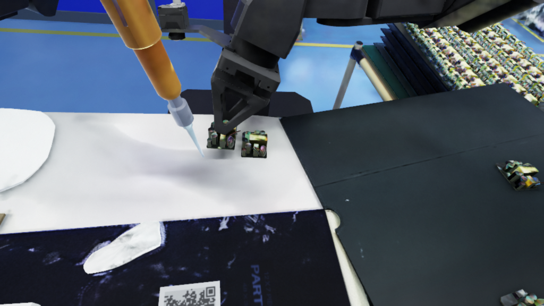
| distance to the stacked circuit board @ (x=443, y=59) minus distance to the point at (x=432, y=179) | 321mm |
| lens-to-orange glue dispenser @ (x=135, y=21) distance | 160mm |
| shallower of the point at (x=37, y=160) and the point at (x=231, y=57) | The point at (x=231, y=57) |
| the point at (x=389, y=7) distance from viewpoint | 301mm |
